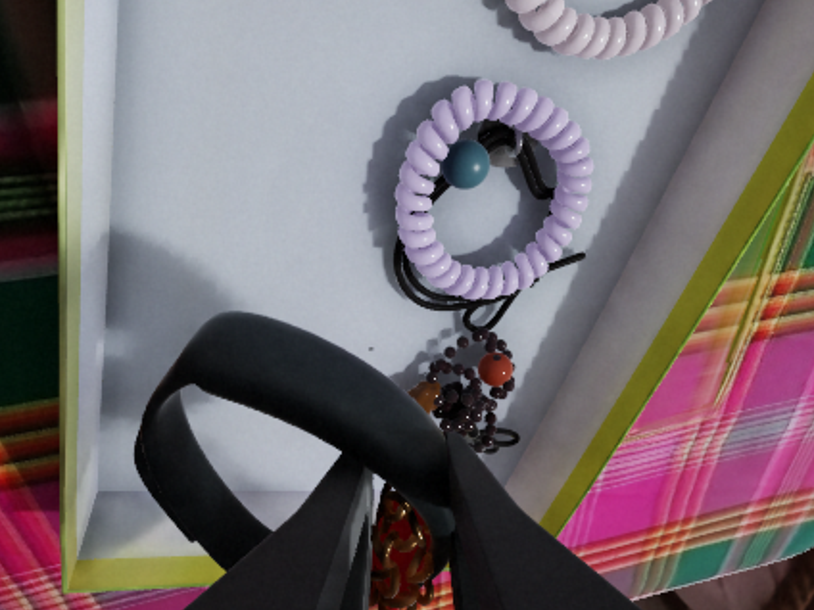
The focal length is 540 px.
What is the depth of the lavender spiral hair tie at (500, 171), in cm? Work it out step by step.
Physical size ≈ 5.3 cm
Edges: (435, 286), (544, 96)
Size in the image = √((544 − 435)² + (286 − 96)²) = 219 px
Distance from the camera = focal length × physical size ÷ size in the image = 540 × 5.3 ÷ 219 = 13.1 cm
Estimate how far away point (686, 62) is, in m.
0.144
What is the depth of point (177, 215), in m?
0.133
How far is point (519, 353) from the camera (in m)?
0.186
